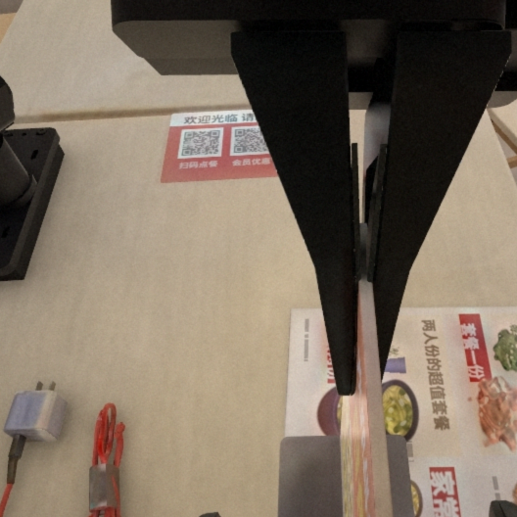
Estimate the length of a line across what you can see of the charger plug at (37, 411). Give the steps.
Physical span: about 4.3 cm
Opposite edges: (28, 441), (45, 389)
Apparent span = sqrt((45 - 28)^2 + (441 - 389)^2) = 55 px
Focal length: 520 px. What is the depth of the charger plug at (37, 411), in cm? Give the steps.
Distance = focal length * physical span / apparent span = 520 * 4.3 / 55 = 40.7 cm
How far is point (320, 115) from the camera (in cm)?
9.6
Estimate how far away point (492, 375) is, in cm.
44.0
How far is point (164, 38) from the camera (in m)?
0.099
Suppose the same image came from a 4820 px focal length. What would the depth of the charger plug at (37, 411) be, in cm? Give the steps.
Distance = focal length * physical span / apparent span = 4820 * 4.3 / 55 = 376.8 cm
